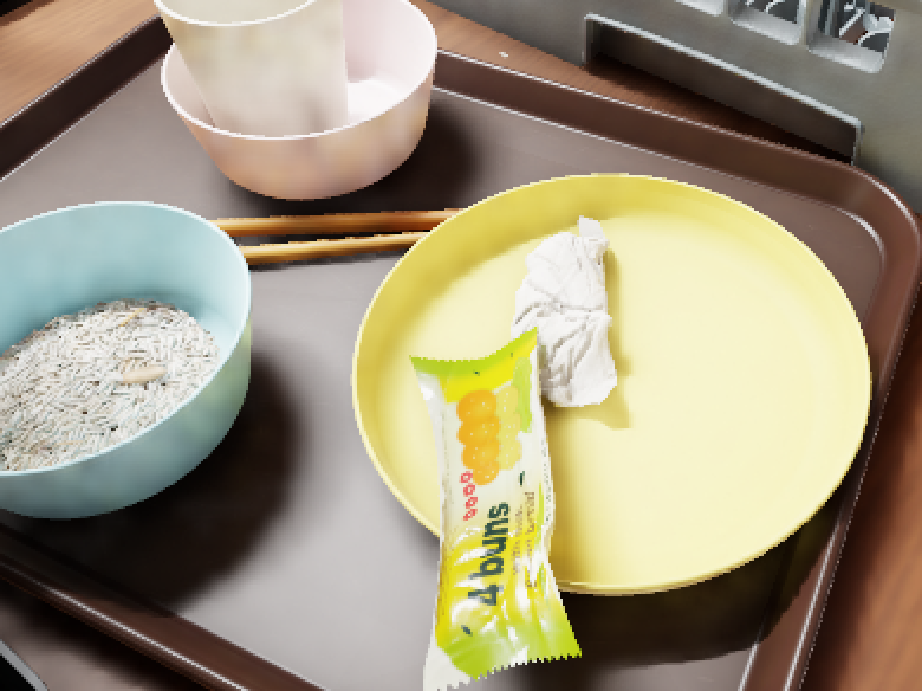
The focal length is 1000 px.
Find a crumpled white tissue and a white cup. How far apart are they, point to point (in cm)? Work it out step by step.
Crumpled white tissue: pixel (578, 337), depth ≈ 37.2 cm
White cup: pixel (235, 29), depth ≈ 39.1 cm
Offset across the image ≈ 17.8 cm
Depth offset = 39.1 - 37.2 = 1.9 cm
Total distance = √(offset across the image² + depth offset²) = √(17.8² + 1.9²) = 17.9 cm
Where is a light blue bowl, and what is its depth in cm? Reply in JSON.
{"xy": [43, 280], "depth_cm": 38.2}
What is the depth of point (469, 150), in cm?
47.6
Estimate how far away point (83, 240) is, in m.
0.382
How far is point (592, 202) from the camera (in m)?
0.432
